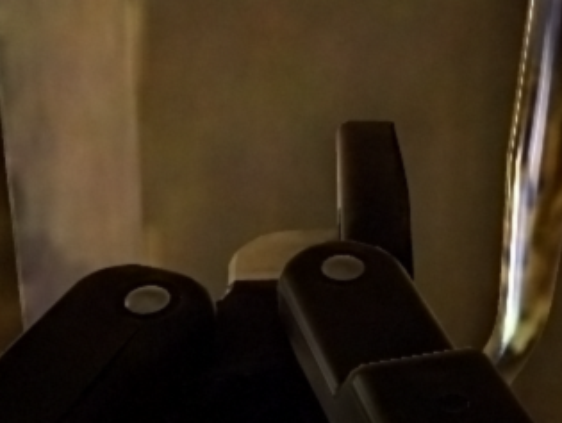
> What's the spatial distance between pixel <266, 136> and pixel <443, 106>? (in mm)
27 millimeters
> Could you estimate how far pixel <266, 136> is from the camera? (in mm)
188 millimeters
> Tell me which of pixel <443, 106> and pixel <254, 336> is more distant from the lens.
Pixel <443, 106>
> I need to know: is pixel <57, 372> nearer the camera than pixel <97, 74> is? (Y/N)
Y
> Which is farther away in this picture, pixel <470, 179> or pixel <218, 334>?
Pixel <470, 179>
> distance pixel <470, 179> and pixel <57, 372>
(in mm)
102 millimeters
